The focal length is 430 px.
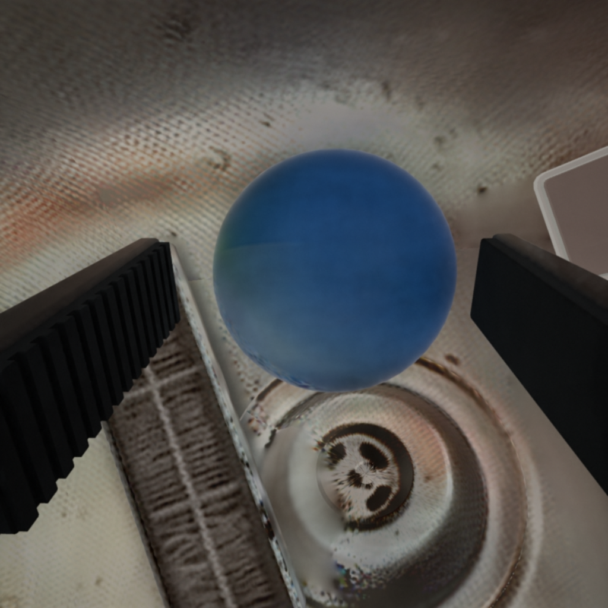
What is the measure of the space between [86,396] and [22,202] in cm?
14.0

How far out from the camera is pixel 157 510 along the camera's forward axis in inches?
6.16

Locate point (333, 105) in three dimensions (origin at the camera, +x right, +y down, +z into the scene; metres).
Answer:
(0.010, -0.067, 0.144)

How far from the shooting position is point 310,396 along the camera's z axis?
17.0cm

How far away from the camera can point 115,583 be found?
170 mm

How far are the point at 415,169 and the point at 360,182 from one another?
0.230 feet

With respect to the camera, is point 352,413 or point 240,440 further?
point 352,413

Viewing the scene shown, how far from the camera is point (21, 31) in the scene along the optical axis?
0.355ft

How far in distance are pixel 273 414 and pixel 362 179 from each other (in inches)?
4.14

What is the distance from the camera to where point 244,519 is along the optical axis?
0.153 metres

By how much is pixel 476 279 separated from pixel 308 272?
1.60 inches

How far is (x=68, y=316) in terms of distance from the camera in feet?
0.200

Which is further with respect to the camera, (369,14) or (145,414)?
(145,414)

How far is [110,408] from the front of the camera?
72mm

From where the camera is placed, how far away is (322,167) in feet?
0.332

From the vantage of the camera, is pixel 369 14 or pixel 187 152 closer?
pixel 369 14

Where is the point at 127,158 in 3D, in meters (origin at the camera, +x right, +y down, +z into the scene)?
(-0.066, -0.054, 0.159)
